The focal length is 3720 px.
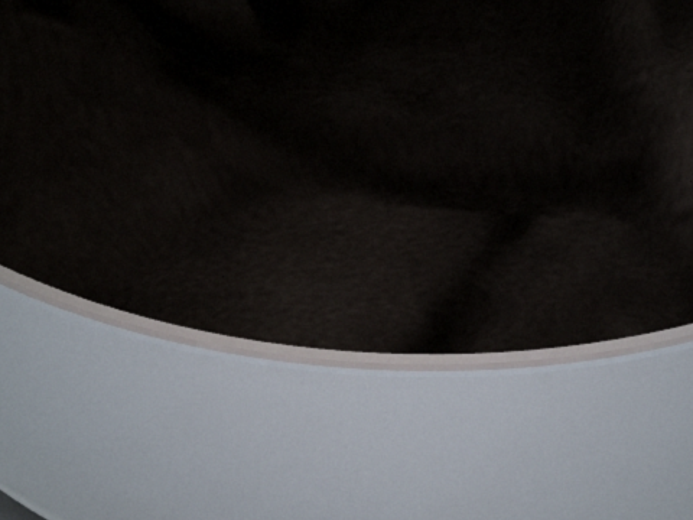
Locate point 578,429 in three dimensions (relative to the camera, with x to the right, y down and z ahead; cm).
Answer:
(3.1, 2.2, 49.1)

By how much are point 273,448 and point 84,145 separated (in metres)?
0.11

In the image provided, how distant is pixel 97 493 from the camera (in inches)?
20.37

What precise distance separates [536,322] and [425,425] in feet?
0.26

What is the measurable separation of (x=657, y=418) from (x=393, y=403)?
0.04 meters

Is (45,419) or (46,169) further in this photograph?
(46,169)

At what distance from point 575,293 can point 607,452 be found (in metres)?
0.07

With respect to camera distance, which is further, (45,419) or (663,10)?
(663,10)

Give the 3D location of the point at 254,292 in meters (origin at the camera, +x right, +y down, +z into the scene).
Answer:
(-0.014, 0.005, 0.576)

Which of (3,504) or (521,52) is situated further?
(521,52)

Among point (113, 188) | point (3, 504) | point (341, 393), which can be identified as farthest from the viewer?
point (113, 188)

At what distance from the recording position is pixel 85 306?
0.49 metres

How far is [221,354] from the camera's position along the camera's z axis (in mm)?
481

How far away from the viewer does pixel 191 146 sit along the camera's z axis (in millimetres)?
597

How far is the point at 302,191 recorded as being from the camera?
60.0 centimetres

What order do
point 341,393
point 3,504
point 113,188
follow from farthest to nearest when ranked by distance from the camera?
point 113,188 → point 3,504 → point 341,393

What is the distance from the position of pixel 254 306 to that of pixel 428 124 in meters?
0.05

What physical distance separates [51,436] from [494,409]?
0.07 m

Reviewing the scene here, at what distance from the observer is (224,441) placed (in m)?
0.49

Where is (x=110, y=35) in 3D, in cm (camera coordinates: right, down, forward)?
(-3.8, -3.6, 59.8)

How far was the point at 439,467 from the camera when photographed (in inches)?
19.45

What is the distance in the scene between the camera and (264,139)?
0.60 meters

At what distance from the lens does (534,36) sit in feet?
2.03
